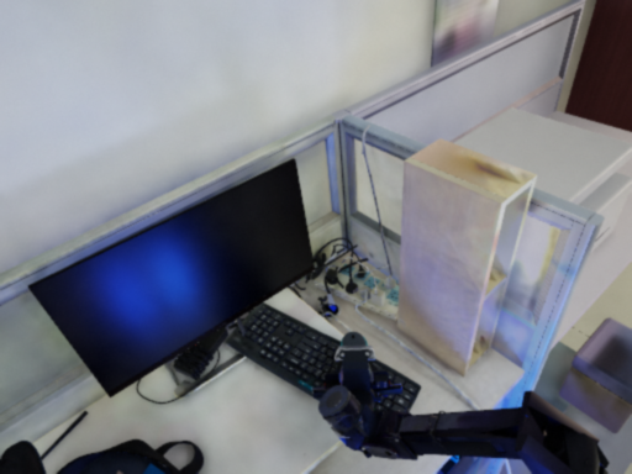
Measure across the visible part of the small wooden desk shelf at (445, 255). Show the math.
Actual size ≈ 22.8 cm
Endpoints: (401, 244), (510, 273)
Size in the image = √((510 - 401)² + (273 - 244)²) = 113 px
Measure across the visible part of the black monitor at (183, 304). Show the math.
Actual size ≈ 54.3 cm
Endpoints: (77, 355), (309, 244)
Size in the image = √((309 - 77)² + (355 - 244)²) = 257 px
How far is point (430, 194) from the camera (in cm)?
83.3
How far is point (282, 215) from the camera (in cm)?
100.6
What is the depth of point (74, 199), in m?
0.846
